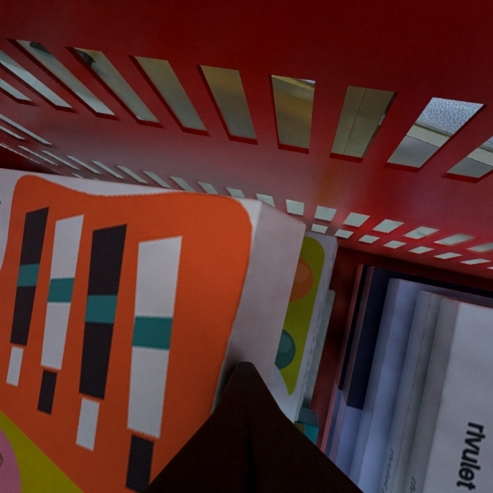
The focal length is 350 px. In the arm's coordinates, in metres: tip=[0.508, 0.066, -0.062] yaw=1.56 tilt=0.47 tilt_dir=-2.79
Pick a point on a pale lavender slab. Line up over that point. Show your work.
Pale lavender slab: pixel (387, 395)
Going straight down, the gripper lands at: (247, 374)
Offset right in the image: about 0.062 m
Offset up in the image: about -0.037 m
Image right, in the arm's axes = (cos(yaw), sin(yaw)) = (cos(1.56), sin(1.56)) = (0.011, 1.000)
Image up, in the arm's axes = (-sin(yaw), cos(yaw)) = (-1.000, 0.011)
Move = offset right * image right + offset up * image up = 0.062 * (0.011, 1.000) + (-0.037) * (-1.000, 0.011) = (0.038, 0.062) m
Target = tip + move = (0.508, 0.066) + (0.038, 0.062) = (0.546, 0.128) m
Length of the move = sqrt(0.038^2 + 0.062^2) = 0.073 m
Lined up to begin with (within 0.02 m)? 0.073 >= 0.02, so no
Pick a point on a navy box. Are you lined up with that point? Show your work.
Navy box: pixel (342, 370)
Going straight down, the gripper lands at: (247, 374)
Offset right in the image: about 0.043 m
Offset up in the image: about -0.038 m
Image right, in the arm's axes = (cos(yaw), sin(yaw)) = (cos(1.56), sin(1.56)) = (0.011, 1.000)
Image up, in the arm's axes = (-sin(yaw), cos(yaw)) = (-1.000, 0.011)
Move = offset right * image right + offset up * image up = 0.043 * (0.011, 1.000) + (-0.038) * (-1.000, 0.011) = (0.038, 0.043) m
Target = tip + move = (0.508, 0.066) + (0.038, 0.043) = (0.546, 0.109) m
Length of the move = sqrt(0.038^2 + 0.043^2) = 0.057 m
Lined up (within 0.02 m)? 0.057 >= 0.02, so no
